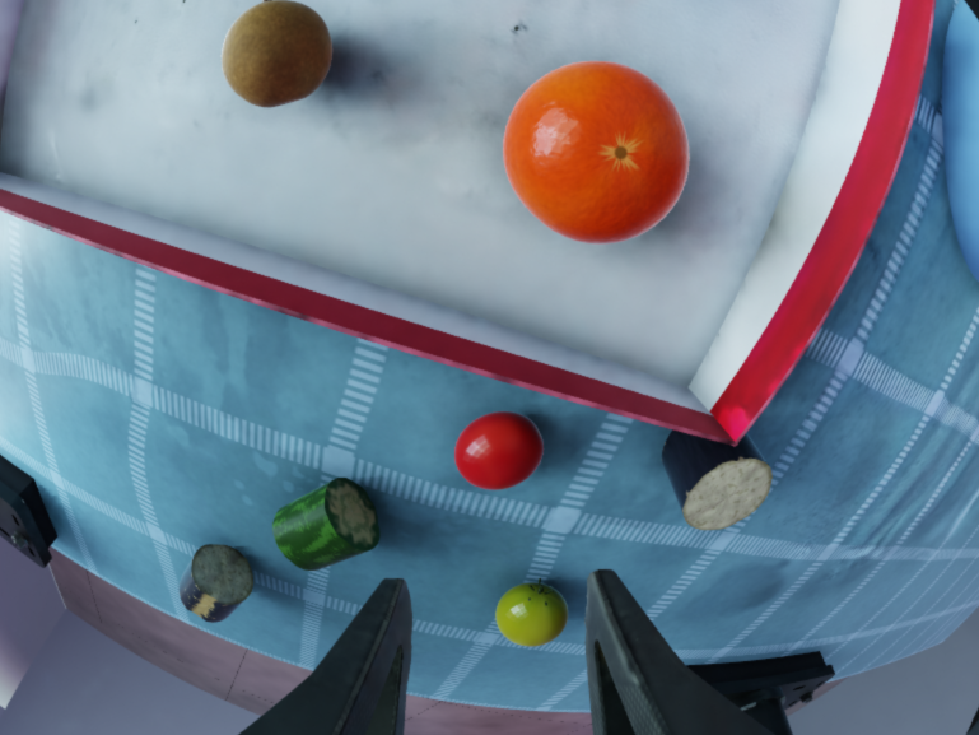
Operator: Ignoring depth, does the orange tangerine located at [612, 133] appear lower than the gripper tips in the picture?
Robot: no
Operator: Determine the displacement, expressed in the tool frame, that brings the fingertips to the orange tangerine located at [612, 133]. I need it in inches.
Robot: right: 0.8; up: 3.6; forward: 1.2
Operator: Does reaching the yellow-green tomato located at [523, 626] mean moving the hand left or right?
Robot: right
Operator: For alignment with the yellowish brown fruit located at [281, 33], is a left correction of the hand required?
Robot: yes
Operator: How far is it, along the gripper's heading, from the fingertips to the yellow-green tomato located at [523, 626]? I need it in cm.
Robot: 4.3
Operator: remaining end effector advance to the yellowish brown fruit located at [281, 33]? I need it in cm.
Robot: 3.8
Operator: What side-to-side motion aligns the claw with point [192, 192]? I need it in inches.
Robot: left: 3.8
